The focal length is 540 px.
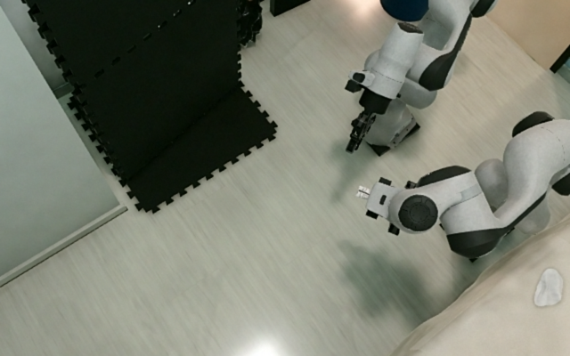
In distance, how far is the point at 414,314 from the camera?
1778 millimetres

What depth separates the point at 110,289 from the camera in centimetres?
175.4

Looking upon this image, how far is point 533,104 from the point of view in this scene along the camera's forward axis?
2.152 meters

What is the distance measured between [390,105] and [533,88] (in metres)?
0.770

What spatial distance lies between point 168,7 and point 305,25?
930 mm

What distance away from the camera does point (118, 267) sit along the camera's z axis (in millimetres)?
1786

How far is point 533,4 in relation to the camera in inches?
94.08

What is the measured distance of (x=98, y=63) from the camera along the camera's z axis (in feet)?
4.450

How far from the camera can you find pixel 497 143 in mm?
2067

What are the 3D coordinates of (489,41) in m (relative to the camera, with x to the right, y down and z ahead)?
(0.867, -0.580, 2.272)

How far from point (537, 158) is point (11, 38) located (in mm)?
1064

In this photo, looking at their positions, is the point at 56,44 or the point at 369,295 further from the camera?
the point at 369,295

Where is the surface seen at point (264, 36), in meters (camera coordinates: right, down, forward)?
(-0.087, -0.587, 2.215)

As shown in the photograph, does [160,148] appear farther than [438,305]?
Yes

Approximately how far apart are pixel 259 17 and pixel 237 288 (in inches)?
40.99

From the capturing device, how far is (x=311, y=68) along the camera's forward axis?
2.161 meters

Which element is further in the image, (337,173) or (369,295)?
(337,173)
